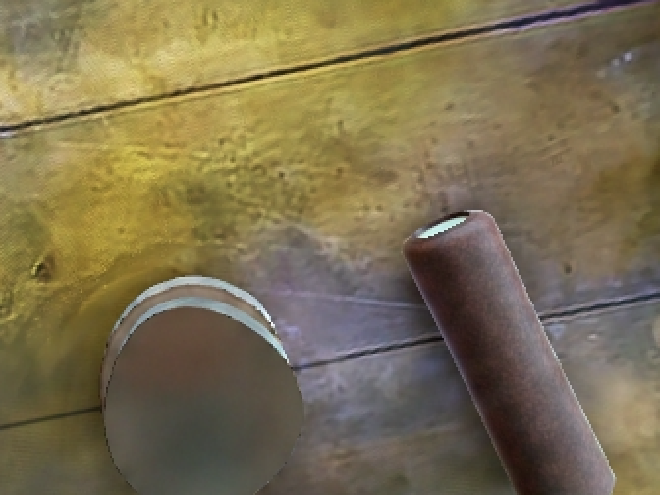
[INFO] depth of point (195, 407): 0.24 meters.
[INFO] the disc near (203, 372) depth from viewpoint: 0.24 meters.
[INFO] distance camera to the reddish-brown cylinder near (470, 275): 0.26 meters.
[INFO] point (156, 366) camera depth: 0.24 meters.
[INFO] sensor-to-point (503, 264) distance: 0.26 meters.
